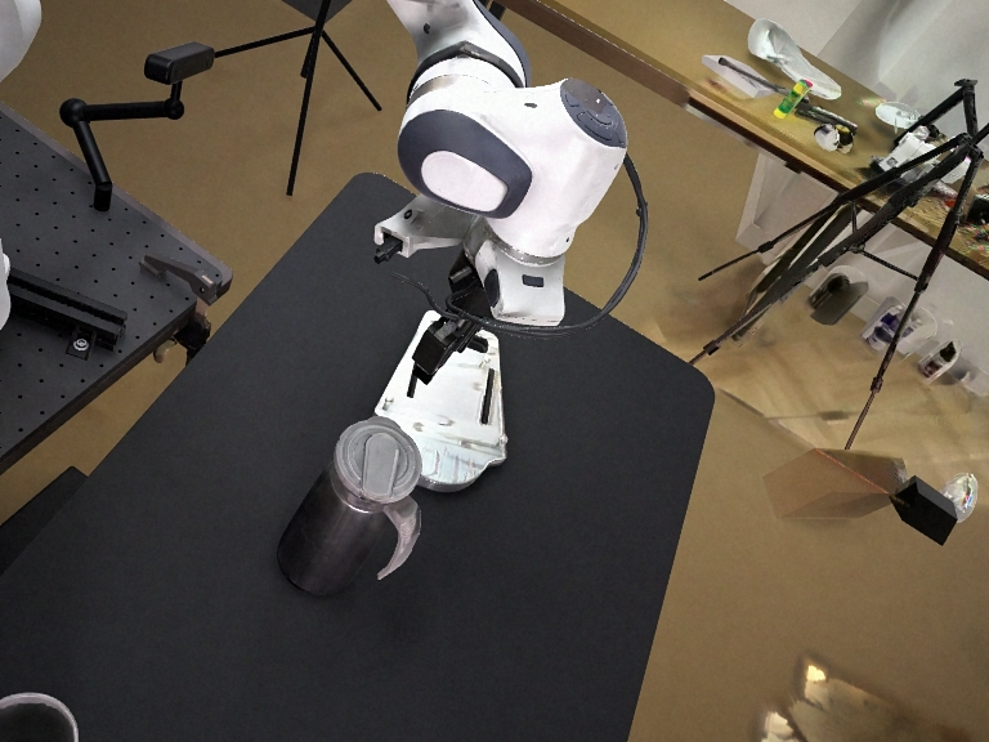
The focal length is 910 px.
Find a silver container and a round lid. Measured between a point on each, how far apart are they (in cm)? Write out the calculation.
Silver container: at (325, 544), depth: about 93.5 cm
Round lid: at (368, 461), depth: about 86.7 cm
Offset in the image plane: about 10.7 cm
Depth offset = 93.5 - 86.7 = 6.8 cm
Total distance = sqrt(offset in the image plane^2 + depth offset^2) = sqrt(10.7^2 + 6.8^2) = 12.7 cm
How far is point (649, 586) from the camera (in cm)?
121.8
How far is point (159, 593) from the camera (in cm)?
95.5
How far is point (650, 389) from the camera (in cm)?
143.9
